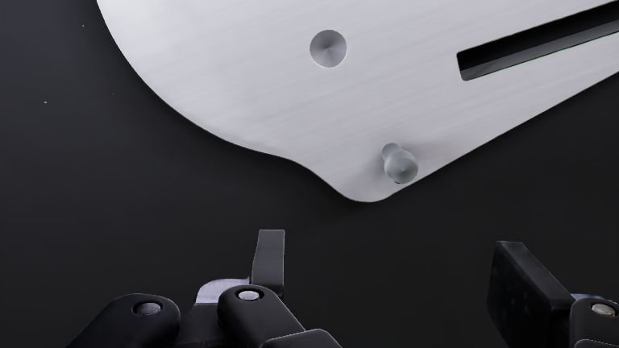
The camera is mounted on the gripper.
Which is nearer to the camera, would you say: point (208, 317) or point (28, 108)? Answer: point (208, 317)
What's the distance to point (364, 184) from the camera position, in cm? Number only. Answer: 22.8
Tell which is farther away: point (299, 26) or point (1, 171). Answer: point (1, 171)
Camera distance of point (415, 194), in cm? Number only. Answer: 25.2
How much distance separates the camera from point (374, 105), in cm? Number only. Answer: 22.0
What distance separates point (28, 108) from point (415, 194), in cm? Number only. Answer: 15.8
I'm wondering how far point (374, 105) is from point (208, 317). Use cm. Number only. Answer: 12.0
